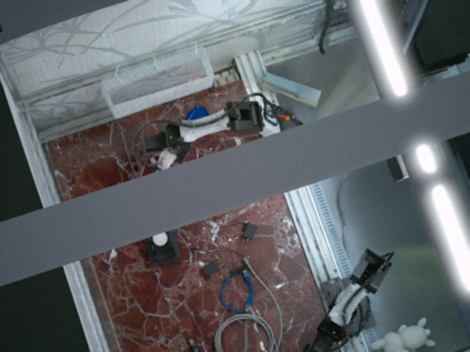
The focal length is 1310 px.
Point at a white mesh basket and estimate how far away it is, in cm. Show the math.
Location: (198, 83)
Edges: (103, 96), (209, 60)
Apparent size = √((209 − 103)² + (96 − 60)²) = 112 px
Real size ≈ 35.5 cm
Depth = focal length × real size / apparent size = 1310 × 35.5 / 112 = 415.2 cm
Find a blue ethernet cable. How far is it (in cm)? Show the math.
Location: (248, 280)
Edges: (234, 274), (238, 312)
Apparent size = √((238 − 234)² + (312 − 274)²) = 38 px
Real size ≈ 12.7 cm
Depth = focal length × real size / apparent size = 1310 × 12.7 / 38 = 437.8 cm
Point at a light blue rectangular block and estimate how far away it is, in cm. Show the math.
Location: (282, 89)
Edges: (263, 81), (318, 100)
Apparent size = √((318 − 263)² + (100 − 81)²) = 58 px
Real size ≈ 19.6 cm
Depth = focal length × real size / apparent size = 1310 × 19.6 / 58 = 442.7 cm
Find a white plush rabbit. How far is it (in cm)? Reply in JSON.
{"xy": [414, 337], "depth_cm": 426.0}
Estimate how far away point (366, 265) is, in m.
3.970
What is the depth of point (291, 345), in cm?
430.0
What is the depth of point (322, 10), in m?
4.181
